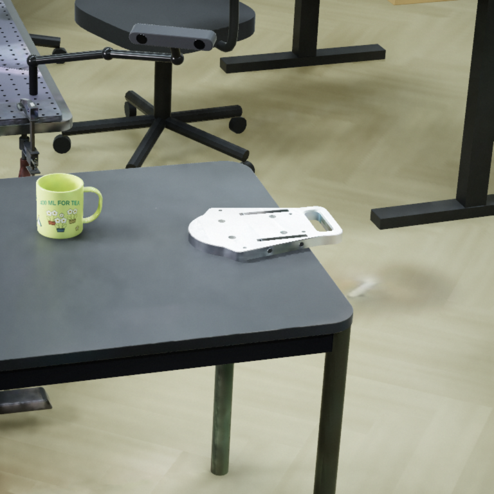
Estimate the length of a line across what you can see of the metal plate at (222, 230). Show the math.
Actual size ~ 28.7 cm
Edge pixels: (187, 235), (342, 233)
Size in the image = sqrt((342 - 187)**2 + (235 - 233)**2) = 155 px
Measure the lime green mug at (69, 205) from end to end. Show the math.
Actual size ~ 12.2 cm
Edge pixels: (36, 205), (102, 205)
Size in the image = 102 - 36 = 66 px
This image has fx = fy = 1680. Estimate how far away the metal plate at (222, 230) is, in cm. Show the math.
Distance from the camera = focal length * actual size / size in the image = 1680 * 28.7 / 155 = 311.1 cm
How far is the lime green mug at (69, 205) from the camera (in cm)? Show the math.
Distance from the camera = focal length * actual size / size in the image = 1680 * 12.2 / 66 = 310.5 cm
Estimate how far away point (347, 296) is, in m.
4.493
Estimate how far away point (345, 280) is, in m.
4.572
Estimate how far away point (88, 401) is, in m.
3.965
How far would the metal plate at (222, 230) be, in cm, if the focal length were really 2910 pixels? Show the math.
Distance from the camera = focal length * actual size / size in the image = 2910 * 28.7 / 155 = 538.8 cm
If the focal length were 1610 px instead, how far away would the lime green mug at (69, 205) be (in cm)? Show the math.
Distance from the camera = focal length * actual size / size in the image = 1610 * 12.2 / 66 = 297.6 cm
